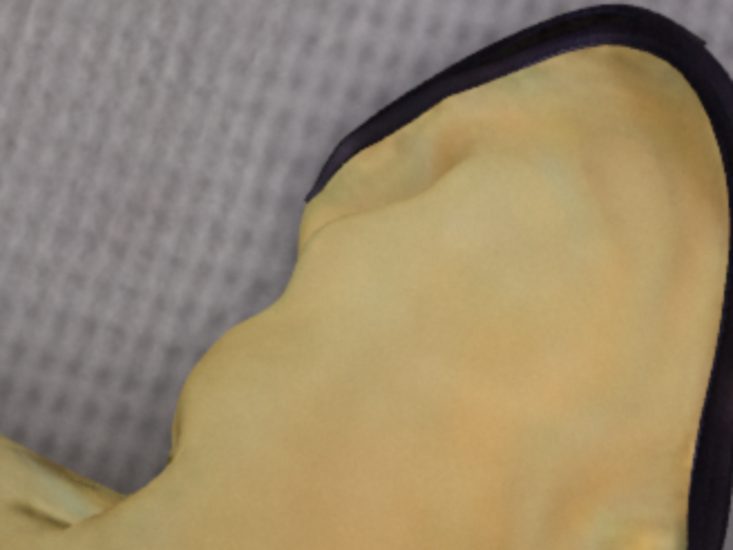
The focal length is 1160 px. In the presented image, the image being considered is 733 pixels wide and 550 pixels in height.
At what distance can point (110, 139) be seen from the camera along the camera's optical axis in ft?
1.071

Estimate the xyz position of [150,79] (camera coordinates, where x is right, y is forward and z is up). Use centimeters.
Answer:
(-6.1, 32.9, 5.5)

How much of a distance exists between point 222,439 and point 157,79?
0.130 m

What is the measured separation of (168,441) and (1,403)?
0.155 feet

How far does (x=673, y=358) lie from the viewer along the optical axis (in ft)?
1.037

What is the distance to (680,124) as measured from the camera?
0.315 metres

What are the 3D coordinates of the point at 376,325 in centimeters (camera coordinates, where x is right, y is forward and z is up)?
(0.2, 27.6, -1.2)

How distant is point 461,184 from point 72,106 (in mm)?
115

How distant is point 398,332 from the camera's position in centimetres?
27.9

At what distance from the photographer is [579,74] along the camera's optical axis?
319 millimetres

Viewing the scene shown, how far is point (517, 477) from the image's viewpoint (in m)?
0.295

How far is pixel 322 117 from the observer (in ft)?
1.079

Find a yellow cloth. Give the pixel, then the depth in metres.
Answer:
(477, 490), 0.291 metres

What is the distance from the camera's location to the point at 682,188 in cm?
32.2

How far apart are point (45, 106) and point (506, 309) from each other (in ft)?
0.462
